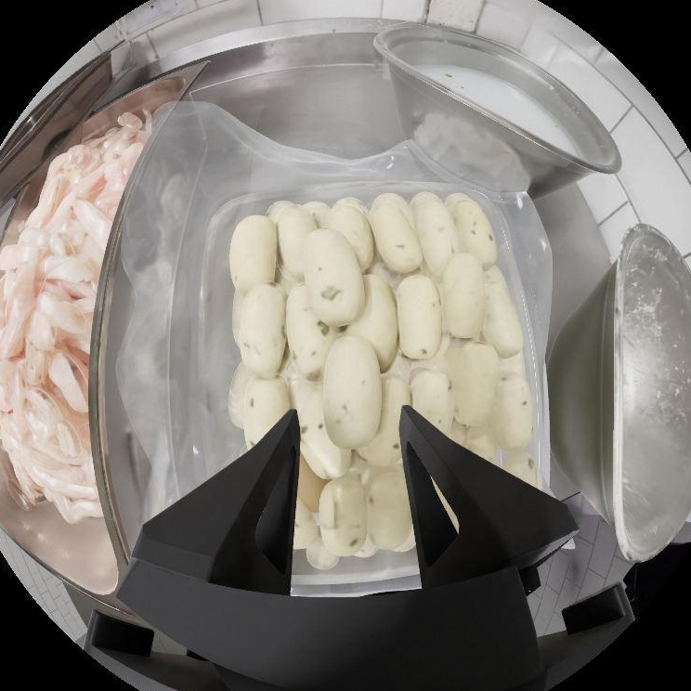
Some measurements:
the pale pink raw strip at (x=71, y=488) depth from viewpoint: 0.135 meters.
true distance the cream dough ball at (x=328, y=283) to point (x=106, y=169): 0.274 meters.
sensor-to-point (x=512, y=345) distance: 0.160 meters.
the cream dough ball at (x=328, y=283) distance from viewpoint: 0.135 meters.
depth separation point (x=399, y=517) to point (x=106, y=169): 0.022 meters.
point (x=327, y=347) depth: 0.158 meters.
